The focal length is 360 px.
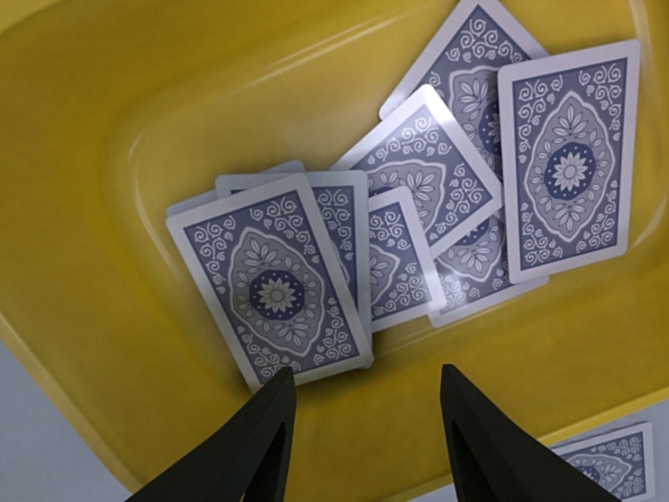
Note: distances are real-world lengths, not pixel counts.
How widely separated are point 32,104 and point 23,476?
0.186m

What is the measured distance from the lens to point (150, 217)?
0.147 metres

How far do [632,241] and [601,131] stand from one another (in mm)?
56

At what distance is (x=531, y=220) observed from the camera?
14.1 centimetres

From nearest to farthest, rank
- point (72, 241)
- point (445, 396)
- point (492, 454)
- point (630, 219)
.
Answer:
point (492, 454) → point (445, 396) → point (72, 241) → point (630, 219)

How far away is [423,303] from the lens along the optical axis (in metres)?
0.152

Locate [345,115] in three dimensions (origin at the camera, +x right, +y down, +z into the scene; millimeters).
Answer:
(5, -52, 137)

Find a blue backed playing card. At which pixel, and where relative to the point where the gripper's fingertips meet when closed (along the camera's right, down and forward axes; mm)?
(399, 146), offset (15, -79, 28)

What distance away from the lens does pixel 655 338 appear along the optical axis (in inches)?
4.74

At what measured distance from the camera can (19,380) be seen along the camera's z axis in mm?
171

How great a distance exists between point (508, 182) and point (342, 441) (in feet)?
0.398

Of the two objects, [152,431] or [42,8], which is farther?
[152,431]

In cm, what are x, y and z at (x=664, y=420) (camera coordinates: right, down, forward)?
(18.2, 9.3, 18.3)

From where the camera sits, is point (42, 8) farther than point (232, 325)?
No

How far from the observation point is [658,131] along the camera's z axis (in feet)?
0.451

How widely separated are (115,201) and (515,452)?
150 mm

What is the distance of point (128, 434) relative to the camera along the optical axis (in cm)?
11.5

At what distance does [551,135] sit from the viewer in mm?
131
